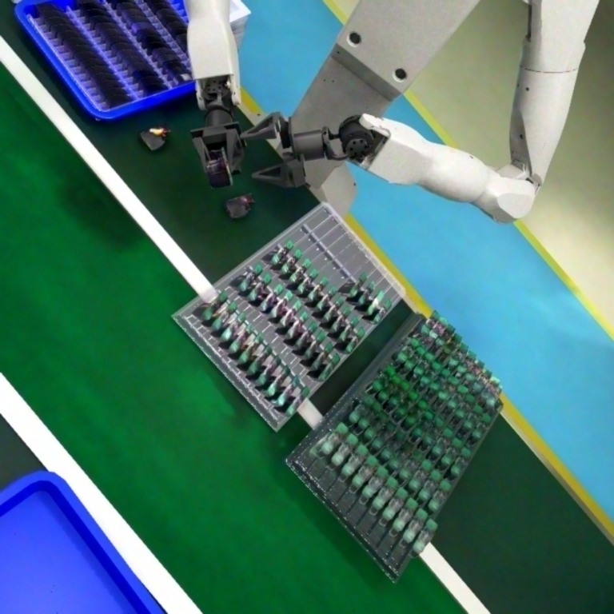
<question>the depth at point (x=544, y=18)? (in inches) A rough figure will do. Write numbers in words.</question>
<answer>Forty-one inches.</answer>
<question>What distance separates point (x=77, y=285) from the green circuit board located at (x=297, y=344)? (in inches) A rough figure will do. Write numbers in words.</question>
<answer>Eighteen inches.</answer>
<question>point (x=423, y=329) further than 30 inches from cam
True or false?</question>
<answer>True.</answer>
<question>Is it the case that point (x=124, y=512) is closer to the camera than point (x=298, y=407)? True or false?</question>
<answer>True.</answer>
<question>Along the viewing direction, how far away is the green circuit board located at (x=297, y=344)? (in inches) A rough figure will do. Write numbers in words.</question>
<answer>Forty-eight inches.</answer>
